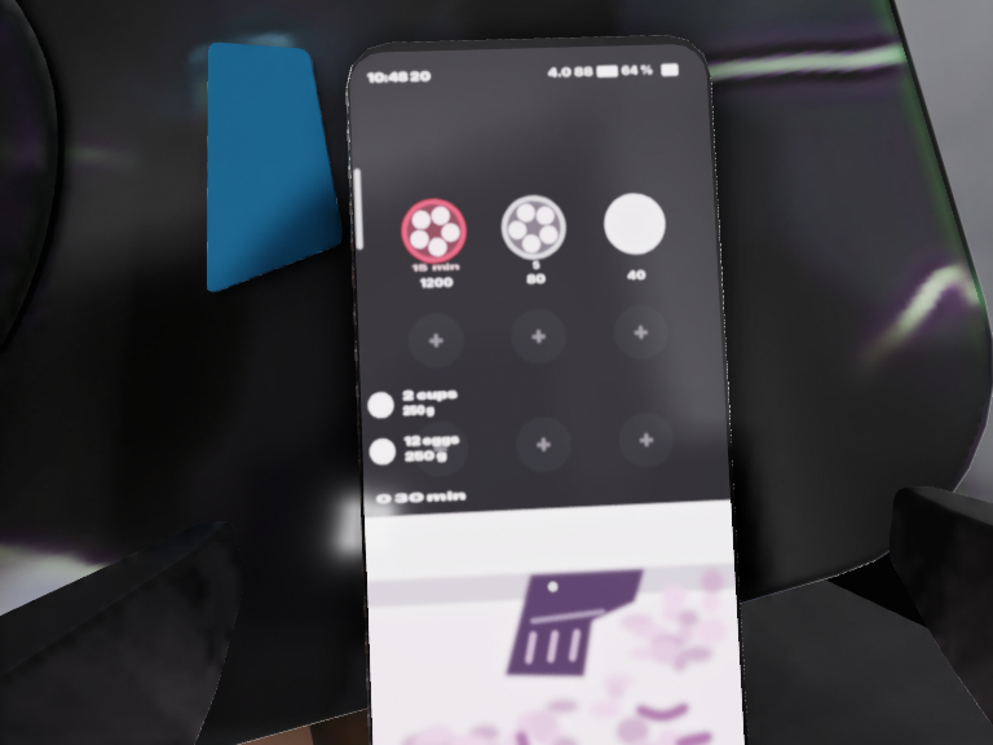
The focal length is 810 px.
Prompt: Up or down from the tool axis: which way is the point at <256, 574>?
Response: down

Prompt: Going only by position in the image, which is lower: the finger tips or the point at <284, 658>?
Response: the point at <284, 658>

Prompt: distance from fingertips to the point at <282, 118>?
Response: 11 cm

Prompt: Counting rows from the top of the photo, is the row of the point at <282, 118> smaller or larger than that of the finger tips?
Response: smaller

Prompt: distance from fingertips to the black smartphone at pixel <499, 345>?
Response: 6 cm

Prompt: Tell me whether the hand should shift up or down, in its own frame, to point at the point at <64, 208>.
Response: up

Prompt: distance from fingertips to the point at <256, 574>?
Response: 8 cm

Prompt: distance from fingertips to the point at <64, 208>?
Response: 12 cm

